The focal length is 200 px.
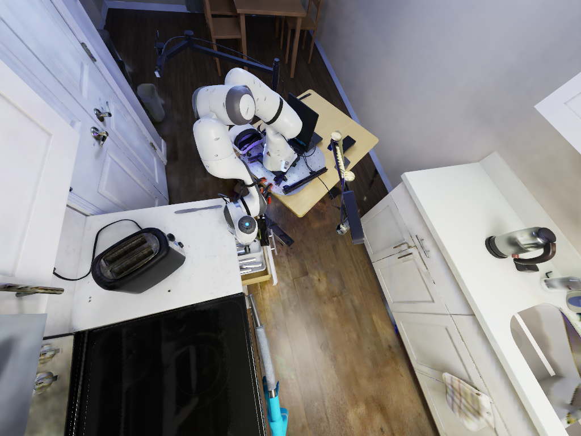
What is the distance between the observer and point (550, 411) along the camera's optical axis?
846 millimetres

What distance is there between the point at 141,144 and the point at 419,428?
3.083 m

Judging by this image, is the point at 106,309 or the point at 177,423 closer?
the point at 177,423

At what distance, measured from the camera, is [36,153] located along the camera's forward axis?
0.415 metres

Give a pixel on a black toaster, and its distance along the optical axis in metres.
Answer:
[143, 252], 0.712 metres

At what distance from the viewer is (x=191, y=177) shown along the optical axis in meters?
2.090

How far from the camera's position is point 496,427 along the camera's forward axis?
1029mm

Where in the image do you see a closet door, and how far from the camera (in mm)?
[81,70], 1069 mm

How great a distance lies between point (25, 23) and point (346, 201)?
4.647ft

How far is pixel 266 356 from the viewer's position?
0.838m

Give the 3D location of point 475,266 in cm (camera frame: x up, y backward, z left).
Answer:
(-26.4, -108.0, -100.5)

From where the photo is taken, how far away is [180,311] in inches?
31.92

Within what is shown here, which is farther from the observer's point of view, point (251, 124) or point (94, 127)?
point (251, 124)

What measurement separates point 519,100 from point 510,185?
1.651 feet

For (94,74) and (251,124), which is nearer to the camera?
(94,74)

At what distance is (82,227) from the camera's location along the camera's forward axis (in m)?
0.879

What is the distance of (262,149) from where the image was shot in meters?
1.269

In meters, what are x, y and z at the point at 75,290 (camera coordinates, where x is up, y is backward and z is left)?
(-0.290, -0.790, 0.857)

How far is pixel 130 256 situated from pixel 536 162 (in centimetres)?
210.9
